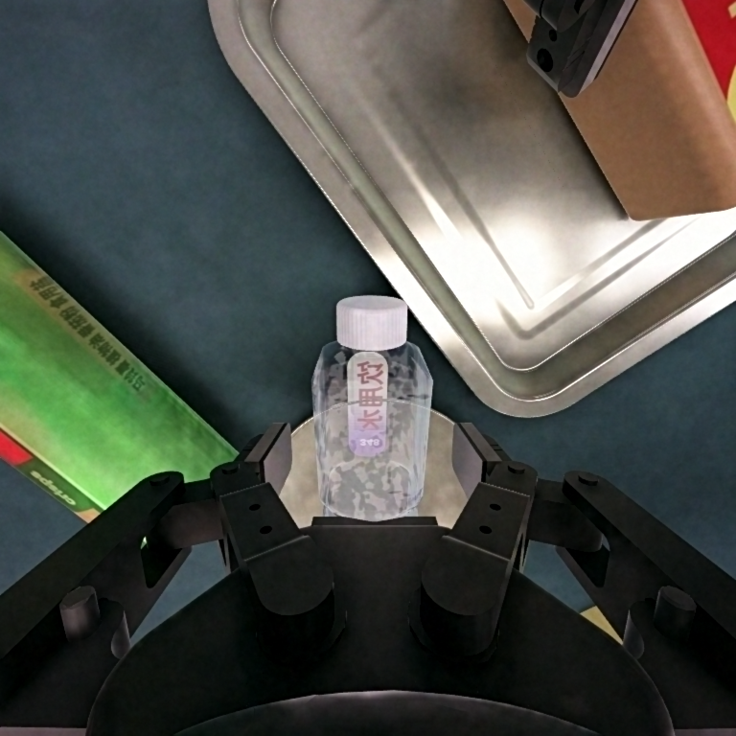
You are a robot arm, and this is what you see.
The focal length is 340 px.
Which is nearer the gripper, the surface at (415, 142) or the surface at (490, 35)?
surface at (415, 142)

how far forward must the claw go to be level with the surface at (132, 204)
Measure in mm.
37

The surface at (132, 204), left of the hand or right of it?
left

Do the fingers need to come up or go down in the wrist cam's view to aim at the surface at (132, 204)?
up

